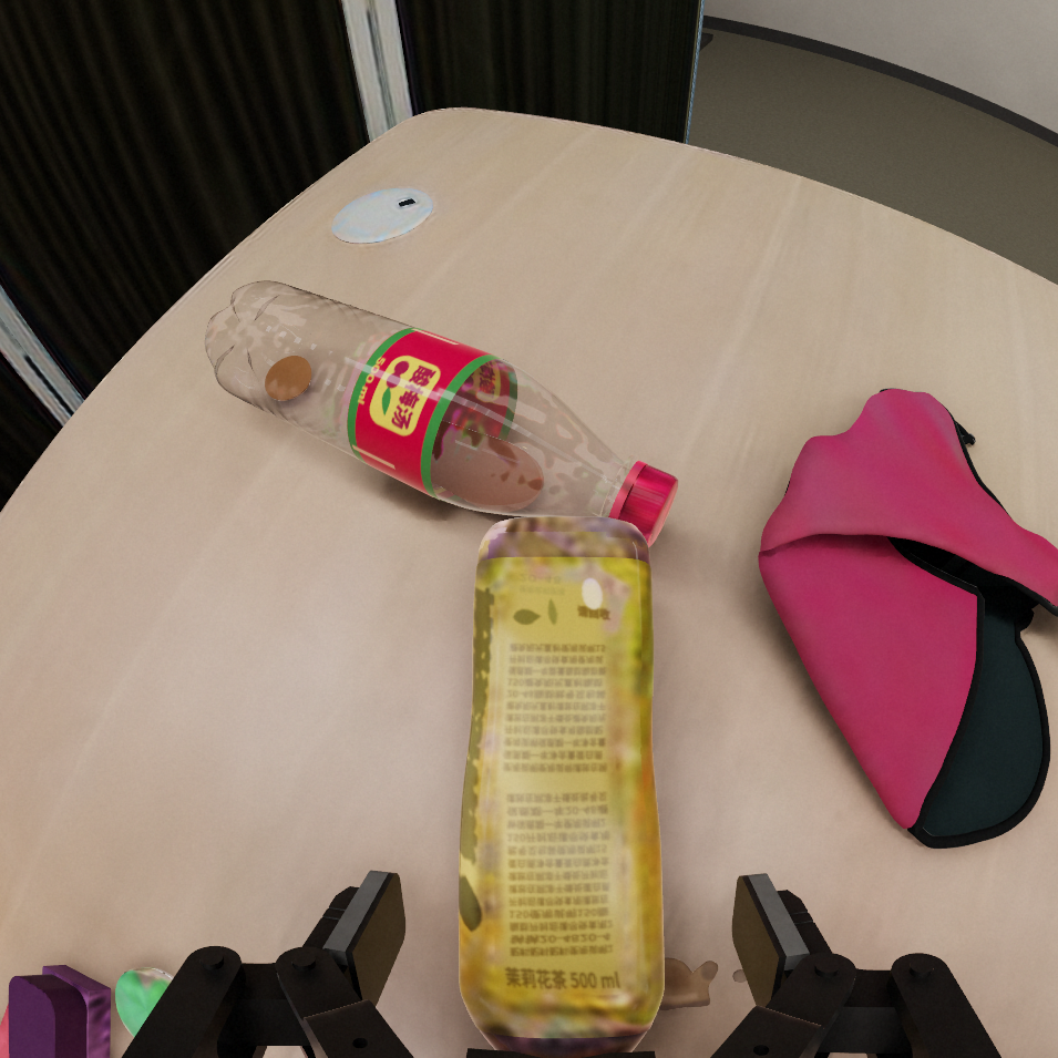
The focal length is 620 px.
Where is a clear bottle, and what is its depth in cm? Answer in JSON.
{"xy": [381, 413], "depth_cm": 22.8}
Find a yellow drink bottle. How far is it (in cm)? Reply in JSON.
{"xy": [561, 697], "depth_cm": 17.3}
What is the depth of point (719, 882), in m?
0.19
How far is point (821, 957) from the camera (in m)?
0.10
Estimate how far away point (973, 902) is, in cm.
18.1
